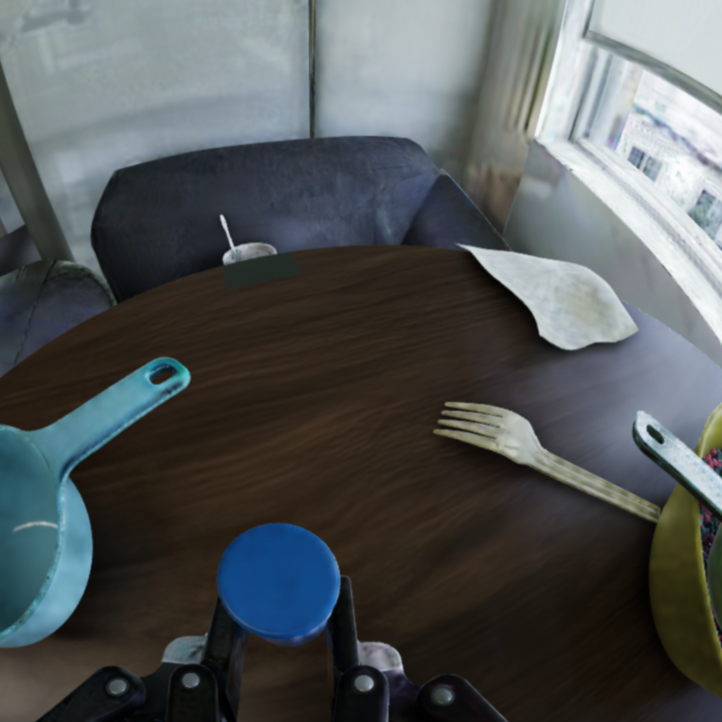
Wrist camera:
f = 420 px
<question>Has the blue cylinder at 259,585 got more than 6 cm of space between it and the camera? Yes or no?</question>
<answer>yes</answer>
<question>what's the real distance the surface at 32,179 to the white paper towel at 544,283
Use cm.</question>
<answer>157.4</answer>
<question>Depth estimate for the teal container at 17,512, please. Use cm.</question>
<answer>14.6</answer>
